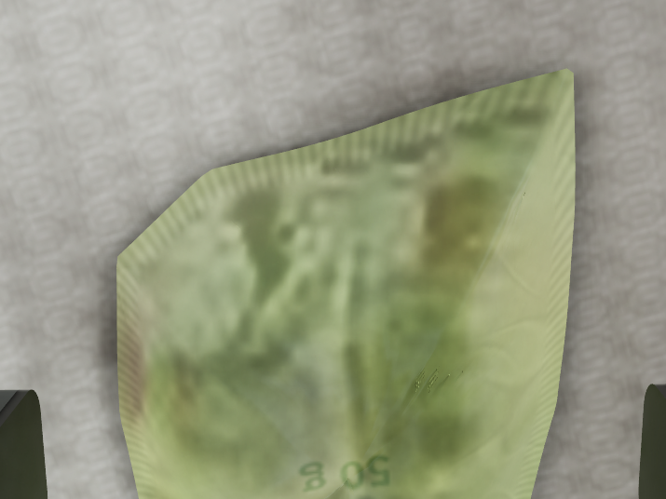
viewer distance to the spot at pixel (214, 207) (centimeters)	17
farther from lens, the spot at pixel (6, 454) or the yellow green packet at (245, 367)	yellow green packet at (245, 367)
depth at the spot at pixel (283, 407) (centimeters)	16
